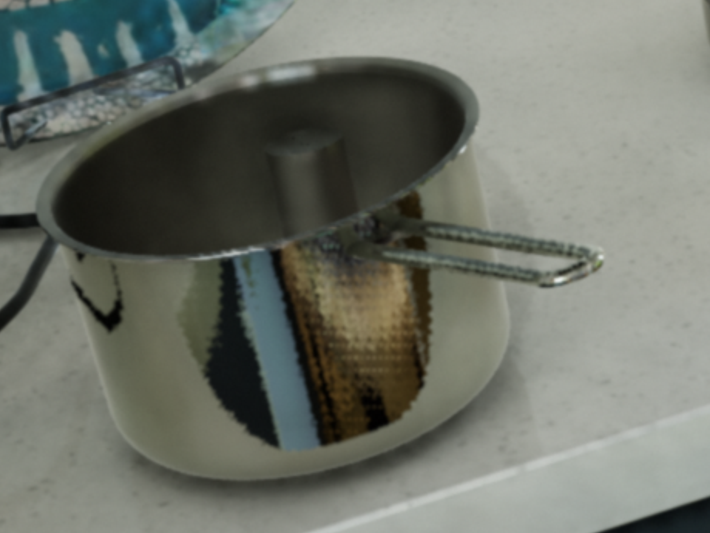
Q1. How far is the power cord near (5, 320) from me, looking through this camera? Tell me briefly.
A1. That's 1.59 meters.

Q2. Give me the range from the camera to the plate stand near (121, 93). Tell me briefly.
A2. It's roughly 1.84 meters from the lens.

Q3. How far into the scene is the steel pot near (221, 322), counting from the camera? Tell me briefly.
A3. That's 1.46 meters.

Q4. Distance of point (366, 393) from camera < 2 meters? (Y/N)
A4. Y

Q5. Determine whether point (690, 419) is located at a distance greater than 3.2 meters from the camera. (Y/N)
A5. N

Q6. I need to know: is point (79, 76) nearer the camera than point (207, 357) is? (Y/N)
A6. N

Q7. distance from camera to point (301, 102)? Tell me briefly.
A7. The camera is 1.59 meters from point (301, 102).

